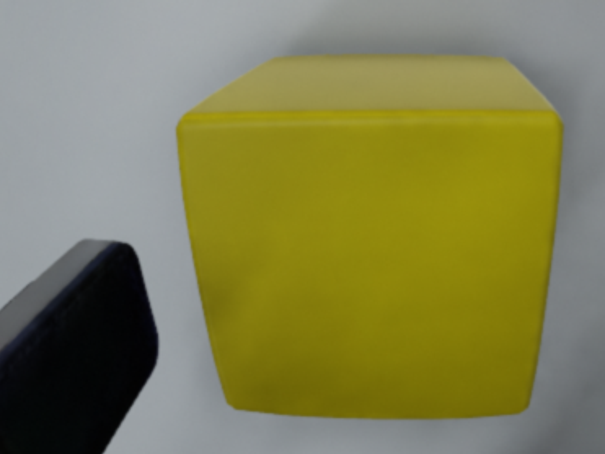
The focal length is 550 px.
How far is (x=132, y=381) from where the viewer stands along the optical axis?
78 mm

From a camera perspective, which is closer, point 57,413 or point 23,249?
point 57,413

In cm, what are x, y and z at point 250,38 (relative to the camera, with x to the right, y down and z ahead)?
(-1.2, -3.9, 11.0)

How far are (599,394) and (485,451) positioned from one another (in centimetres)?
3.8

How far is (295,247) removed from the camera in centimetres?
7.2

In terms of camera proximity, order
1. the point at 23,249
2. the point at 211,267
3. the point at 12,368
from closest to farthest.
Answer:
the point at 12,368
the point at 211,267
the point at 23,249

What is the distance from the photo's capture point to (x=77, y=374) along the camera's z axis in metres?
0.065

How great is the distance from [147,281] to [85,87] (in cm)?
5.2

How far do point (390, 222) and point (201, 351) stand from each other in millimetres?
98

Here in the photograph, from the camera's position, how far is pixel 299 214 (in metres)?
0.070

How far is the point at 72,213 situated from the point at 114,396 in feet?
0.256

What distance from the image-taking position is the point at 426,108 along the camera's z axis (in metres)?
0.062

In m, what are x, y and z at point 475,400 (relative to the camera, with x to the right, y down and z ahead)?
(0.025, 0.027, 0.079)

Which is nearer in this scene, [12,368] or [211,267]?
[12,368]

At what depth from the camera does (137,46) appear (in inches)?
4.55

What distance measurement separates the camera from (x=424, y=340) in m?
0.075

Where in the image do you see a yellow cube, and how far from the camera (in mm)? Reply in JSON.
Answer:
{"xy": [349, 214], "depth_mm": 68}

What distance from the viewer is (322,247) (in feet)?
0.233
